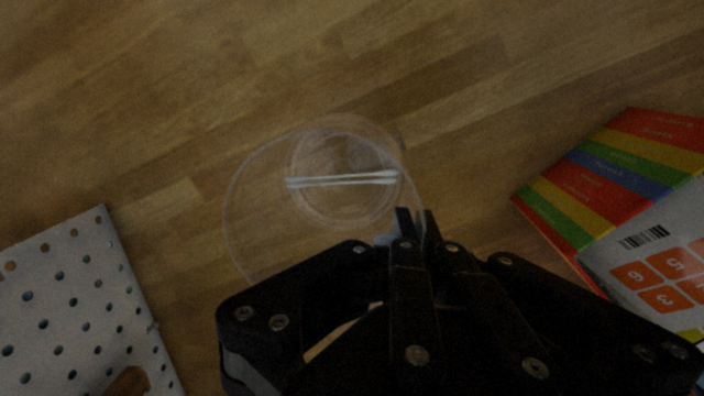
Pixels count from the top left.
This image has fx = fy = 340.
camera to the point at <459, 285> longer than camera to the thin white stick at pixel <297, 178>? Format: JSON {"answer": false}
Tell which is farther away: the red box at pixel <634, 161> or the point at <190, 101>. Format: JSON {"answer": "point at <190, 101>"}
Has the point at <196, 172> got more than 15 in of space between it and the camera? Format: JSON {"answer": false}
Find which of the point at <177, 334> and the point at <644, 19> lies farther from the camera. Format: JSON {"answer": "point at <177, 334>"}
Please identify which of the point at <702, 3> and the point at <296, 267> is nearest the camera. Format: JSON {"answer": "point at <296, 267>"}
